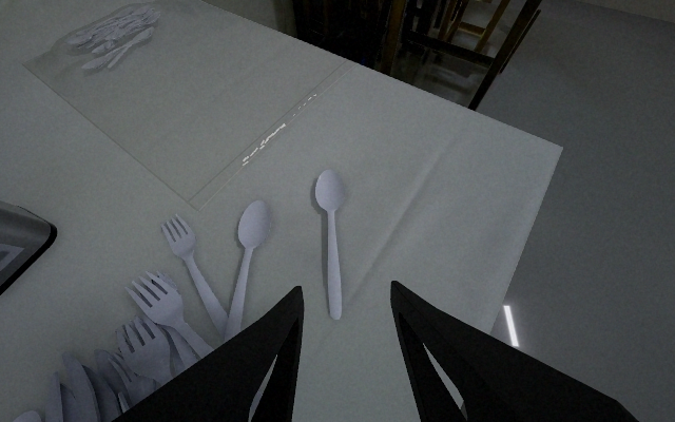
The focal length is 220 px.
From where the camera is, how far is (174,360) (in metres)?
0.171

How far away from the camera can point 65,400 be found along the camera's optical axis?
6.58 inches

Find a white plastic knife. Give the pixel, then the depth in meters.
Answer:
(78, 381), 0.169 meters

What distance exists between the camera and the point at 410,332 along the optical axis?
9.3cm

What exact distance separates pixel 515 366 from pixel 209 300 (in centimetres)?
21.2

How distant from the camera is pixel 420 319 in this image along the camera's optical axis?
7.2 centimetres

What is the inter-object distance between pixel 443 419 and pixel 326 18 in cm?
167.9

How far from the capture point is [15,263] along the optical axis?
8.03 inches

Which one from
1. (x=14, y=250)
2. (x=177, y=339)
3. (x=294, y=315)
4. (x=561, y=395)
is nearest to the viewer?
(x=561, y=395)

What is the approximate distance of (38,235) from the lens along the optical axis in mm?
213

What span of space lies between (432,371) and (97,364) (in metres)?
0.257

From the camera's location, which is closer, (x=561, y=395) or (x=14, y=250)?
(x=561, y=395)

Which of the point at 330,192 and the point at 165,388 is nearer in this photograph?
the point at 165,388

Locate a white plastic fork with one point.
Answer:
[142, 363]

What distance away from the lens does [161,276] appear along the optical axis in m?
0.192

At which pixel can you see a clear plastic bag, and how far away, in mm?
(214, 64), 344 mm

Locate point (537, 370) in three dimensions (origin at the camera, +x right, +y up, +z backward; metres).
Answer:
(0.040, -0.032, -0.044)

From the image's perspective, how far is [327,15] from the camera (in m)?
1.253

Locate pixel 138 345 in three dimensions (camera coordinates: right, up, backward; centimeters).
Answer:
(-14.9, -10.1, -16.4)

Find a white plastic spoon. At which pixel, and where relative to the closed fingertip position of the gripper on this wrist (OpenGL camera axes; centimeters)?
(330, 193), offset (-1.2, 6.1, -12.8)

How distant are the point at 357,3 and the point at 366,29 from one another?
210mm
